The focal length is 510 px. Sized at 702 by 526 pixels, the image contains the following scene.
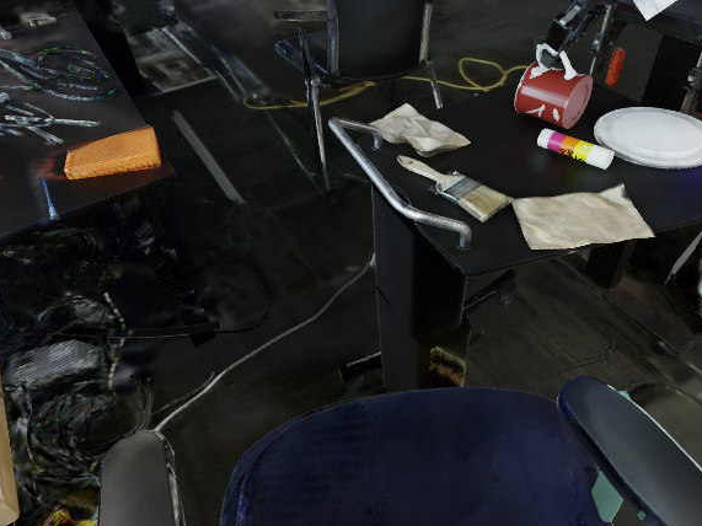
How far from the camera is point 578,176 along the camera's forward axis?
786 mm

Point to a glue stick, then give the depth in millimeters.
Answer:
(575, 148), 801 millimeters

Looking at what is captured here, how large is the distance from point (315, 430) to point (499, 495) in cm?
25.9

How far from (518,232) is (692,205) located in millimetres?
259

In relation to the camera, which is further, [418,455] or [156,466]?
[418,455]

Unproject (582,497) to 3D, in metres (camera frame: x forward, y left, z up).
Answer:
(0.627, -0.289, -0.293)

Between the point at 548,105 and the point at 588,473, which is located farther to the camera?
the point at 548,105

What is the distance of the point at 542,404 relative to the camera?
716 millimetres

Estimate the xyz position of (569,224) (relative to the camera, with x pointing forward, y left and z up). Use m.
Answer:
(0.696, -0.303, 0.054)

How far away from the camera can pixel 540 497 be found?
633 mm

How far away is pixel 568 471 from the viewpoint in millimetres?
649

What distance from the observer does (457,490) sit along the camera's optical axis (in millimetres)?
654

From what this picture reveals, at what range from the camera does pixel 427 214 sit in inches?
24.84

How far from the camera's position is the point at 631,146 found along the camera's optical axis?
32.11 inches

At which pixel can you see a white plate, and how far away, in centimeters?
[659,130], 83.8 centimeters

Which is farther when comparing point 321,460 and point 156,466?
point 321,460

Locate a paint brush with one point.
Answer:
(469, 199)

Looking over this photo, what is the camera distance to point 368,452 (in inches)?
27.35

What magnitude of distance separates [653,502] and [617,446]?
0.063m

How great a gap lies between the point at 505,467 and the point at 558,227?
330 mm
